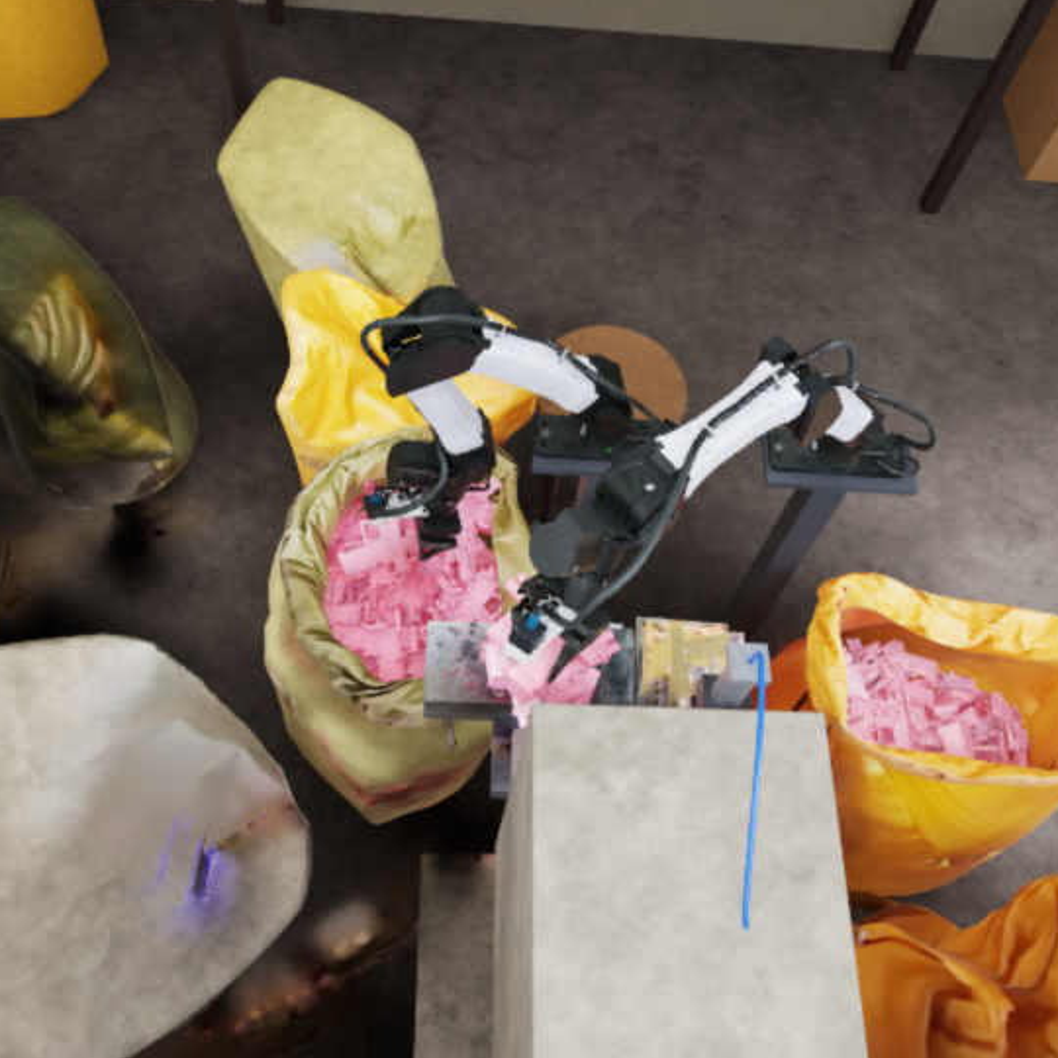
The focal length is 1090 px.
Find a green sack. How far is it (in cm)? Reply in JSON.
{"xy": [49, 381], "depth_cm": 204.6}
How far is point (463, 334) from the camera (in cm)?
128.7
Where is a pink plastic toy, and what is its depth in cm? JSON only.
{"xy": [896, 721], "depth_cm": 194.9}
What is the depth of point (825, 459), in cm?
157.6
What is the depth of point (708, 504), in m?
2.569
